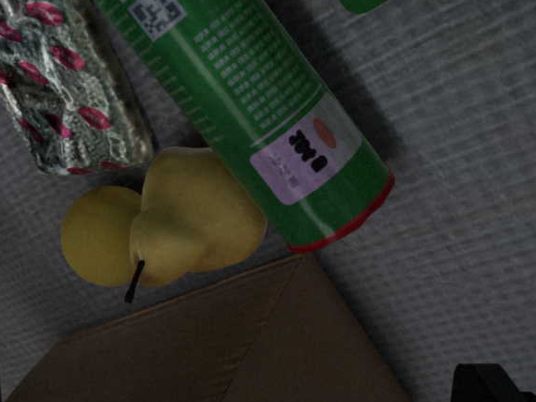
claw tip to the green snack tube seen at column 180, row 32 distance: 218 millimetres
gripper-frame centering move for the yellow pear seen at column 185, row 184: 10 millimetres left; 36 millimetres down
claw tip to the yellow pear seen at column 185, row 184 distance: 253 millimetres
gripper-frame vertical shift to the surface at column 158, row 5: 60 millimetres up
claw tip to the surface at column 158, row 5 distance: 222 millimetres
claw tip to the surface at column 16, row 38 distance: 336 millimetres
